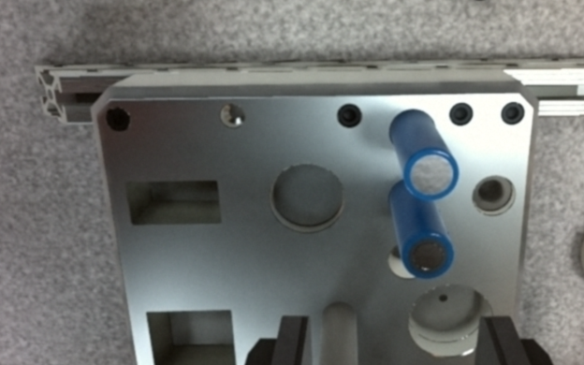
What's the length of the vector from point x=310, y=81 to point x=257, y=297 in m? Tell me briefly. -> approx 0.100 m
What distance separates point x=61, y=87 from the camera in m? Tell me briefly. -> 0.254 m, roughly.
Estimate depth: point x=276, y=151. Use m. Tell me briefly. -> The camera is 0.217 m from point x=276, y=151.
